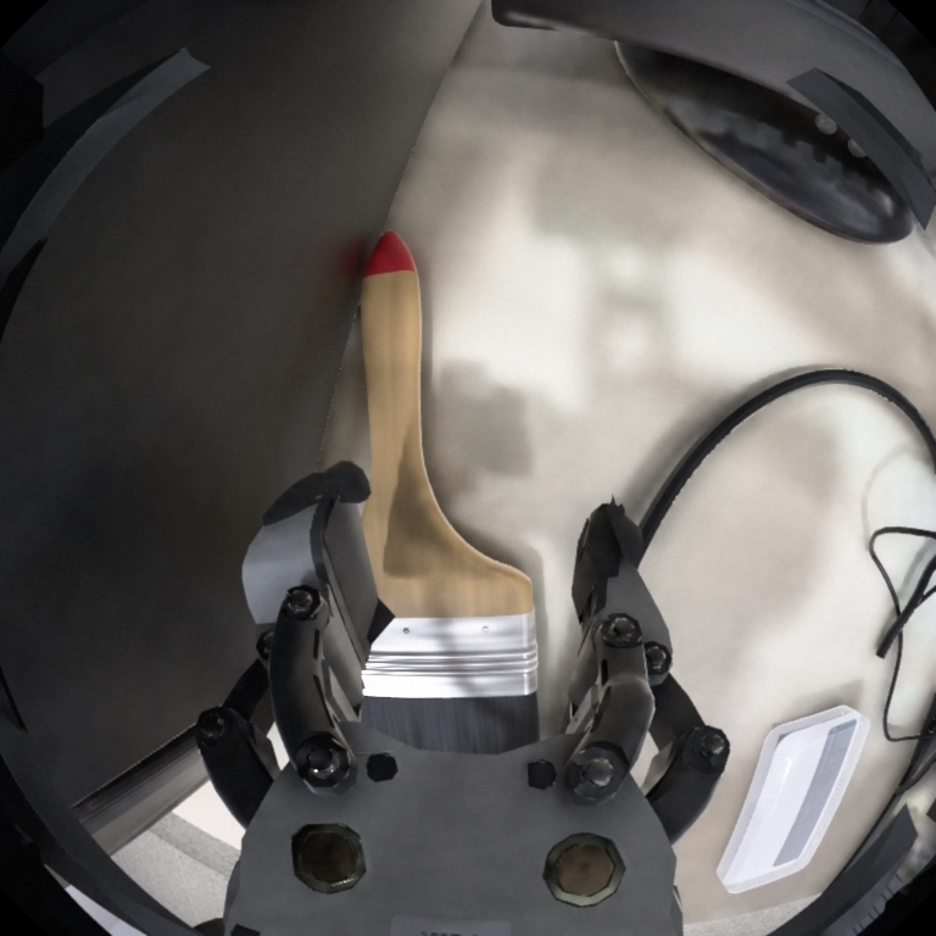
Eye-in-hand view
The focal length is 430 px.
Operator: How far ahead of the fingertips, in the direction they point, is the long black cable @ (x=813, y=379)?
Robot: 5.0cm or so.
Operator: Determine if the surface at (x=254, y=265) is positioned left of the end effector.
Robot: yes
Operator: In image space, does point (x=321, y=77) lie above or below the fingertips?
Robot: Point (x=321, y=77) appears above the fingertips in the image.
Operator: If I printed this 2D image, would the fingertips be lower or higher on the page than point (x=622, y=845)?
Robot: The fingertips are higher in the 2D image.
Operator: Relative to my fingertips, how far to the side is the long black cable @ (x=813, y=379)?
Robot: 14.9cm right, more or less.
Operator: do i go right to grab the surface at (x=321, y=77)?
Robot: no
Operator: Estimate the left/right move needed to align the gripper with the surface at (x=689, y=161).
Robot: 10.5cm right to line up with the surface at (x=689, y=161).
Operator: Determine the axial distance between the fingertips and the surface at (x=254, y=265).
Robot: 1.4cm forward.
